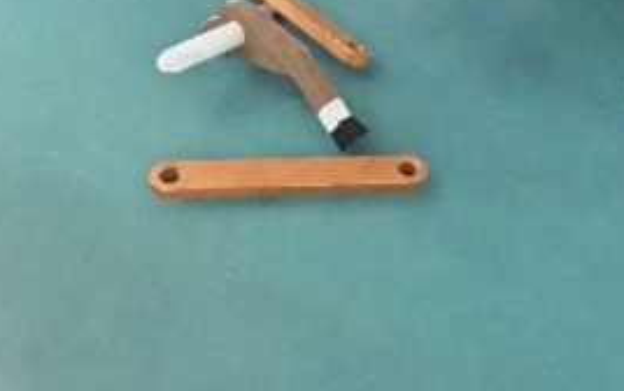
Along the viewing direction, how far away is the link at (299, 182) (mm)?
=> 341mm
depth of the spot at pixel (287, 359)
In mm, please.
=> 301mm
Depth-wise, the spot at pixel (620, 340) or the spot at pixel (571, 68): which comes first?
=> The spot at pixel (620, 340)
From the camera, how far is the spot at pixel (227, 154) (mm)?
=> 358mm
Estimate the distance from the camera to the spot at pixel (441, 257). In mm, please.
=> 329mm
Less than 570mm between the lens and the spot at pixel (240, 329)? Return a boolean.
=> True
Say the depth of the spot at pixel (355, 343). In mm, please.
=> 305mm
